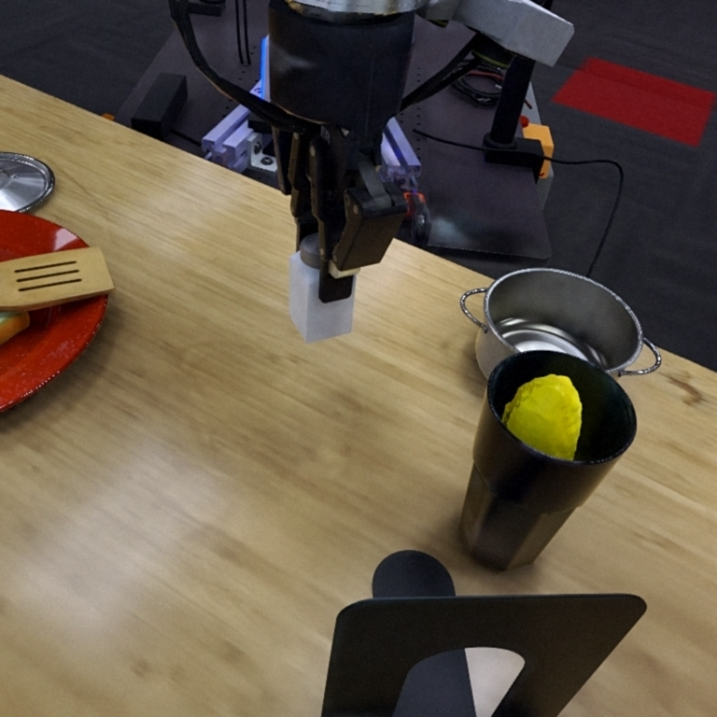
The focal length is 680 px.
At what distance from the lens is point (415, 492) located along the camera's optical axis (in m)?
0.456

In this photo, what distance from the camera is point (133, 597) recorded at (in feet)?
1.269

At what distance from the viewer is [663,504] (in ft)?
1.542

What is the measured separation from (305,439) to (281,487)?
44 mm

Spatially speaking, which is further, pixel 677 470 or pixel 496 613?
pixel 677 470

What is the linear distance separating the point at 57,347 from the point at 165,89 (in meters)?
0.600

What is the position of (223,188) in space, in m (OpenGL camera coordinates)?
(-0.138, 0.174, -0.692)

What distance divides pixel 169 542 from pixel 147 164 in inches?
17.50

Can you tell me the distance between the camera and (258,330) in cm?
55.0

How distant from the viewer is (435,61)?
47.96 inches

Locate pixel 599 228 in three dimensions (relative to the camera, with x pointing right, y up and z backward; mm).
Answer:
(787, 425, -2210)

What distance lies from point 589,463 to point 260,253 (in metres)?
0.389

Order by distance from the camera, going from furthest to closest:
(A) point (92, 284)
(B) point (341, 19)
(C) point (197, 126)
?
(C) point (197, 126) > (A) point (92, 284) > (B) point (341, 19)

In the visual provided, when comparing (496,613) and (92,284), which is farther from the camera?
(92,284)

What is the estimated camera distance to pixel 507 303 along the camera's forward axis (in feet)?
1.868

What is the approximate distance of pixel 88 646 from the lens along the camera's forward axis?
365 mm

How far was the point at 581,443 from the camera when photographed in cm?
39.3
